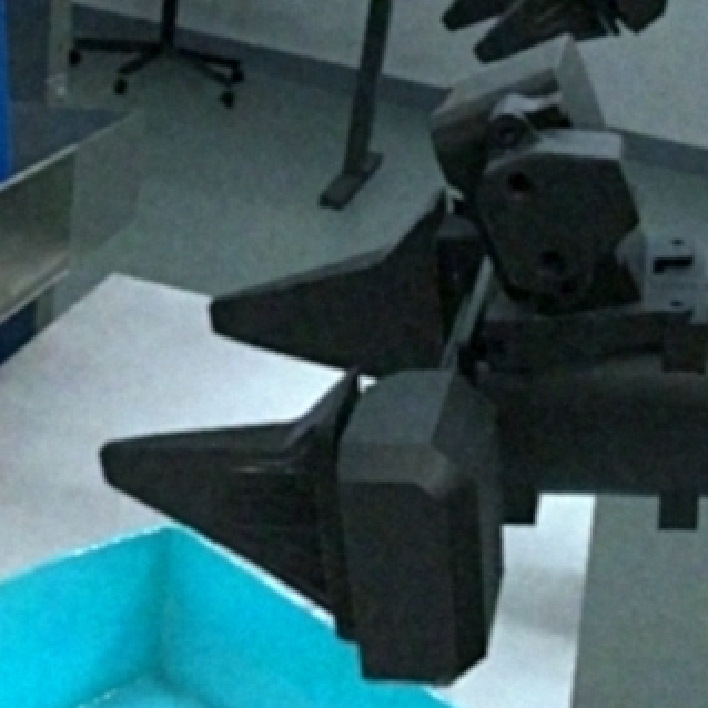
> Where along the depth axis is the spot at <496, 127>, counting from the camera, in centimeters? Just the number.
28.9
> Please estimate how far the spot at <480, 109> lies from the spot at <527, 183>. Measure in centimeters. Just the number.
1.9
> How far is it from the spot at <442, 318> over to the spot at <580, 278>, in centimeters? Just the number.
11.1
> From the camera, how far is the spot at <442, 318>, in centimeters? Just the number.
40.7
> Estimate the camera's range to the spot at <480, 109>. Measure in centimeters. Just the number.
30.3
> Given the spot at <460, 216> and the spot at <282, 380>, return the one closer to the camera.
spot at <460, 216>
